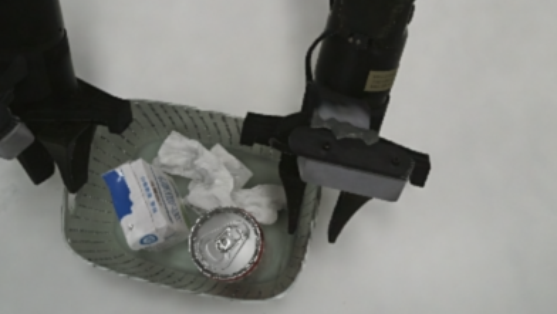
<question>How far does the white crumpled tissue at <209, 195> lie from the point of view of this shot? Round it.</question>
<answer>58 centimetres.</answer>
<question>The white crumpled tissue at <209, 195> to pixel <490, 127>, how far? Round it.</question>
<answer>29 centimetres.</answer>
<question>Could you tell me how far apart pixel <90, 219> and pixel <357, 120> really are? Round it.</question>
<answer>30 centimetres.</answer>
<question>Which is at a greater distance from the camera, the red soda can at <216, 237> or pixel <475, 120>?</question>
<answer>Pixel <475, 120>.</answer>
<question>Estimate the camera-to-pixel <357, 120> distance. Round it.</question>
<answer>40 centimetres.</answer>
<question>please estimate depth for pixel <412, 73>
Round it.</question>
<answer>64 centimetres.</answer>
